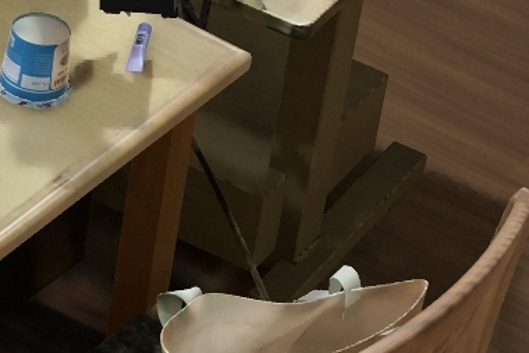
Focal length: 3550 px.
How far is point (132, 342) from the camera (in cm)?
451.2
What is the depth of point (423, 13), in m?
5.993
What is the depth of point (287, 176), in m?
5.181
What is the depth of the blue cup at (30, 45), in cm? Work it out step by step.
Actual size: about 11.6 cm
Endpoints: (30, 12), (30, 107)
Size in the image = 107 - 12 = 95 px
Depth = focal length * actual size / size in the image = 3550 * 11.6 / 95 = 433.5 cm
